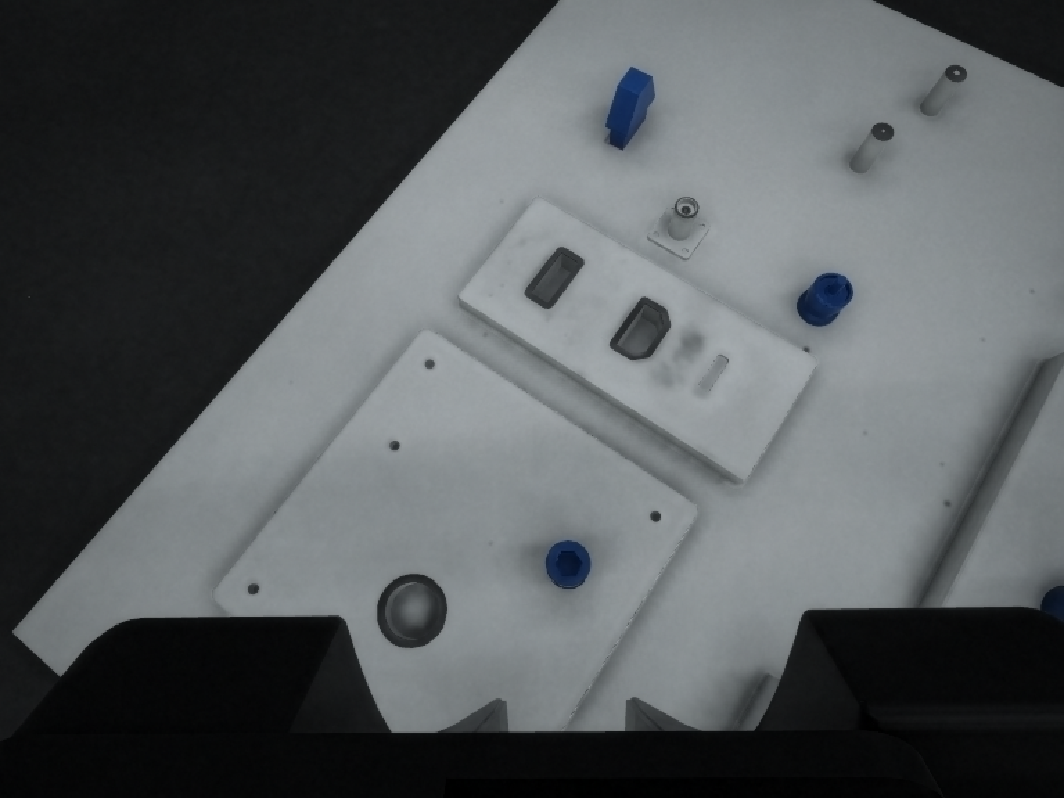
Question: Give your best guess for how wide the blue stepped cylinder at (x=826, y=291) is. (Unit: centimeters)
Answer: around 1.4 centimeters

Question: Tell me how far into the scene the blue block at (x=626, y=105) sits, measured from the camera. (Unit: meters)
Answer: around 0.238 meters

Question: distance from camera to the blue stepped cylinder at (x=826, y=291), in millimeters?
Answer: around 222 millimeters

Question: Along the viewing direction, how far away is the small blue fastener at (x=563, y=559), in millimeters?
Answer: around 190 millimeters

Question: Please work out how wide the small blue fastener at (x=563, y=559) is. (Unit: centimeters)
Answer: around 1.3 centimeters

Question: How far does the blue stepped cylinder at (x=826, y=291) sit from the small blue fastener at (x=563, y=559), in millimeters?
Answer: around 127 millimeters

